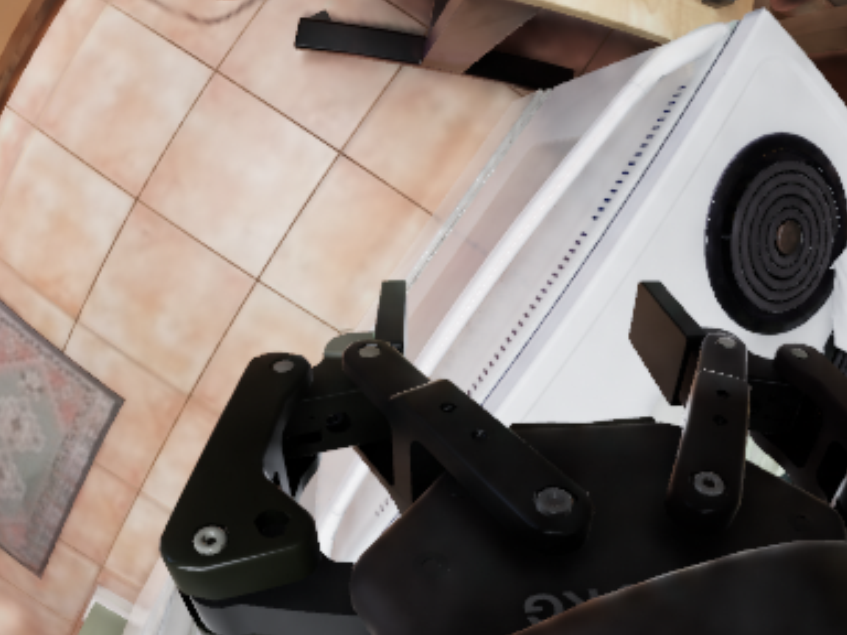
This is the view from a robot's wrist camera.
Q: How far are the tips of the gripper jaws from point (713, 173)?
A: around 35.6 centimetres
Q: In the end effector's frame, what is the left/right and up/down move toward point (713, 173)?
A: right: 21.9 centimetres, then down: 2.5 centimetres
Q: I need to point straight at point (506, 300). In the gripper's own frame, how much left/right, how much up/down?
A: right: 5.5 centimetres, then down: 18.7 centimetres
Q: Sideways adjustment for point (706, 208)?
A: right: 21.3 centimetres
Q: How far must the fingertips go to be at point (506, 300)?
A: around 41.2 centimetres
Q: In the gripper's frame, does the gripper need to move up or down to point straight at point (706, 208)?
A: down
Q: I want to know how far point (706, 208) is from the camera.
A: around 44.9 centimetres
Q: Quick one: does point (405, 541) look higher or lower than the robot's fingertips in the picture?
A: lower
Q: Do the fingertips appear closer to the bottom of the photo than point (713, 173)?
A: yes
